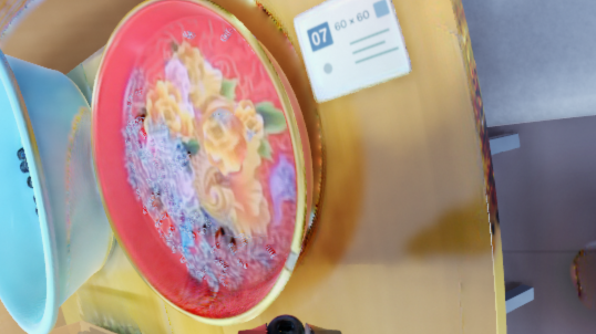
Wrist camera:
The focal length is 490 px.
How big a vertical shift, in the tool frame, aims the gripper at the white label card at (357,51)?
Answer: Move 13.4 centimetres up.
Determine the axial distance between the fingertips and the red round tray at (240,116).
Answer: That'd be 7.9 centimetres.
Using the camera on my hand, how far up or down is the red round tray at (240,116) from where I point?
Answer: Shift 10.8 centimetres up to line up.
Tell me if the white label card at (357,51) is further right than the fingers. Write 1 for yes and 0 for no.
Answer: 1
